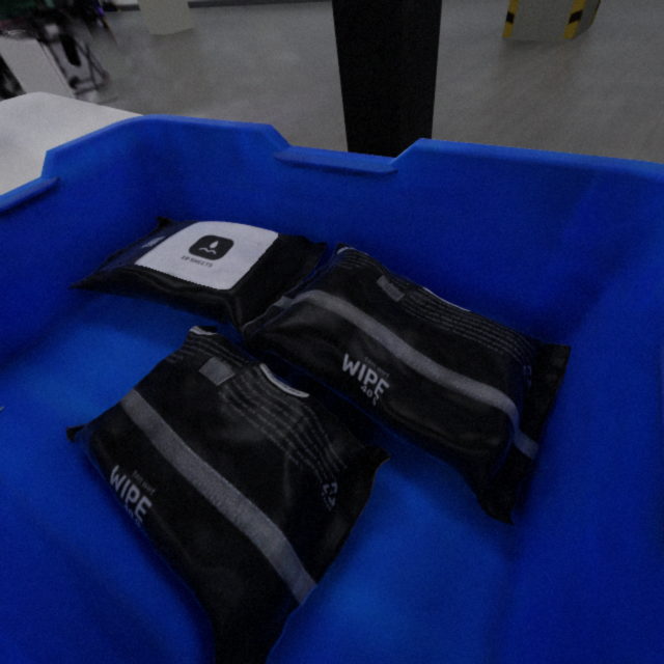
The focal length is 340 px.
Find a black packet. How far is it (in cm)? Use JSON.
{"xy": [376, 360], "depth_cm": 13.3}
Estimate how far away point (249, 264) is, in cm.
18.4
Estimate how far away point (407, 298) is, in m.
0.153
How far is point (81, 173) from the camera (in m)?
0.209
